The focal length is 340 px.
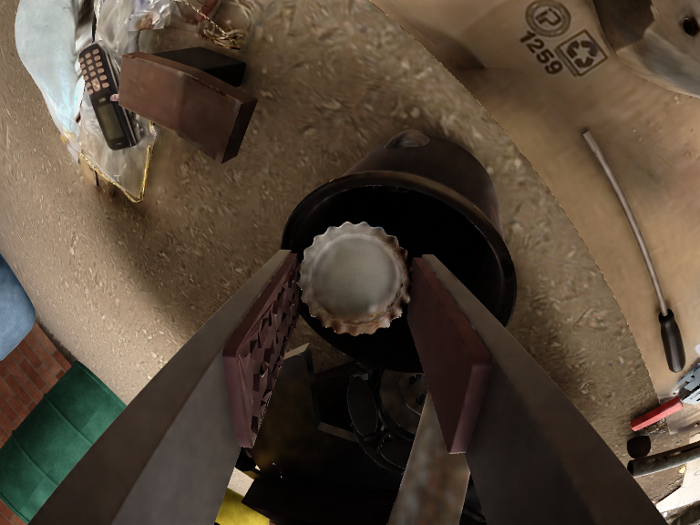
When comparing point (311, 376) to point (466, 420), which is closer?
point (466, 420)

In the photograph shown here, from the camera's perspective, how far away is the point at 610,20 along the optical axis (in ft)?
0.394

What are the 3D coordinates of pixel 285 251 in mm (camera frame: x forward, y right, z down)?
(93, -18, -3)

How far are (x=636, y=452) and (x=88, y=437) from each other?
6.372 feet

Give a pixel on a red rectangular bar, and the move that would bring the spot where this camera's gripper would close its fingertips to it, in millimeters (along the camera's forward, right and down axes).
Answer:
(644, 419), offset (182, 369, 191)

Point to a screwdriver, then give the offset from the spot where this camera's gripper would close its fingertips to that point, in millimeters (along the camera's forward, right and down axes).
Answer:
(671,355), offset (116, 308, 83)

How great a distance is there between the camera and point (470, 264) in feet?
0.841

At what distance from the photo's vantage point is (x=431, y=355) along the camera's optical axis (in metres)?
0.066

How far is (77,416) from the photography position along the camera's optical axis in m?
1.142

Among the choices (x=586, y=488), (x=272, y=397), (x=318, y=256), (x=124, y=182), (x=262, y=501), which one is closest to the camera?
(x=586, y=488)

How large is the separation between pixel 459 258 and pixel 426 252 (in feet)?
0.094

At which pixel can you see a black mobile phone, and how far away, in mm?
[98, 73], 232 mm

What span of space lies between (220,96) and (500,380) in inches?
7.79

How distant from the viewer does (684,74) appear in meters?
0.093

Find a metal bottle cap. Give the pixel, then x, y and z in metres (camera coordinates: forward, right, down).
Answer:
(377,288), at (0.098, 0.008, 0.008)

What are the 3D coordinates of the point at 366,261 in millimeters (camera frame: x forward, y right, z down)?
(98, 5, 0)

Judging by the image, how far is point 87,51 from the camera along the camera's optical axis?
21.5 cm

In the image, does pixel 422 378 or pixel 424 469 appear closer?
pixel 424 469

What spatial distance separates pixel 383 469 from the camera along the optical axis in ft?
0.902

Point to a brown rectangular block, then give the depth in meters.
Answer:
(214, 117), 0.181 meters

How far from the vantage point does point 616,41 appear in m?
0.128

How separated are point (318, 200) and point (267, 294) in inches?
4.09
